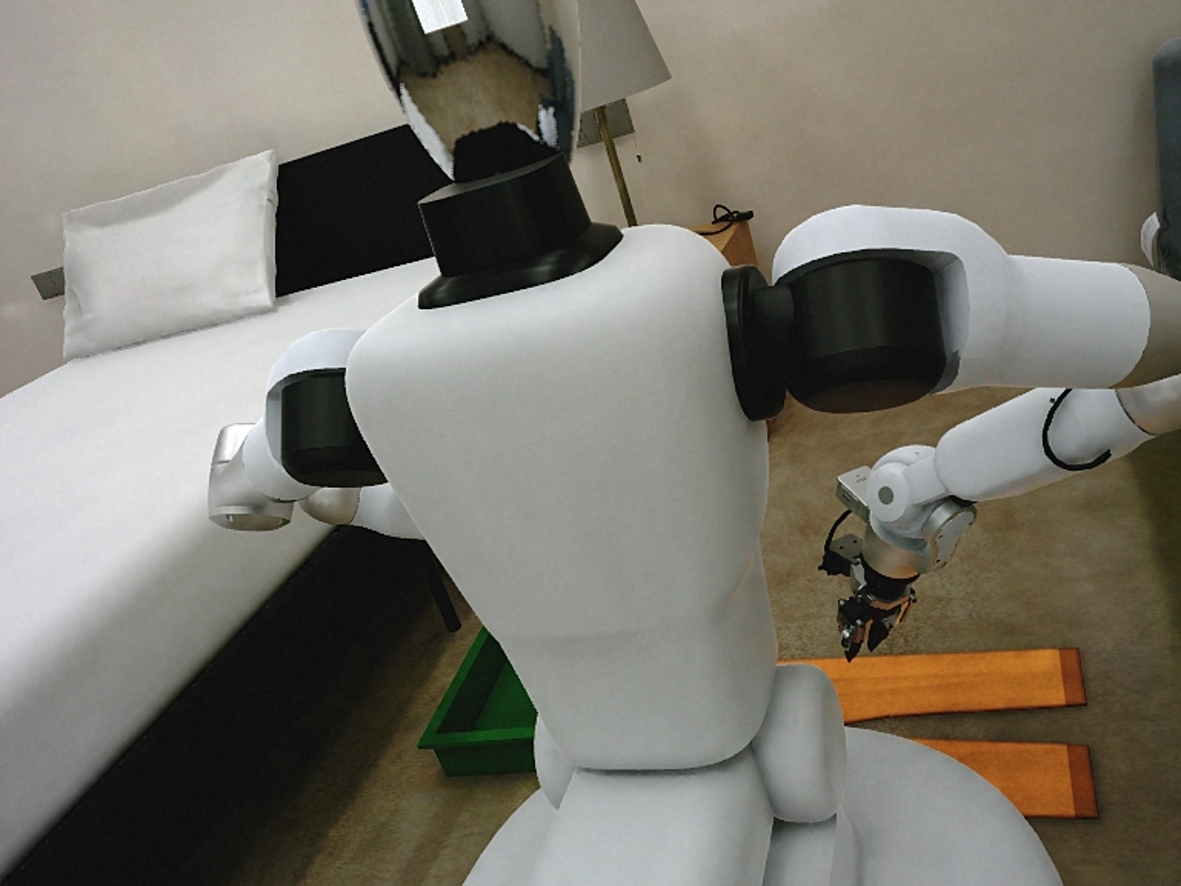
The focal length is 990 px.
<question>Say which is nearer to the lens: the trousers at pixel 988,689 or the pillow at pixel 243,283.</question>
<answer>The trousers.</answer>
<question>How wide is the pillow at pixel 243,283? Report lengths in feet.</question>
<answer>Approximately 1.3 ft.</answer>
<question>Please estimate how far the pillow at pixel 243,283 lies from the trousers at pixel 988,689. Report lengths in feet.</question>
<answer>Approximately 6.8 ft.</answer>
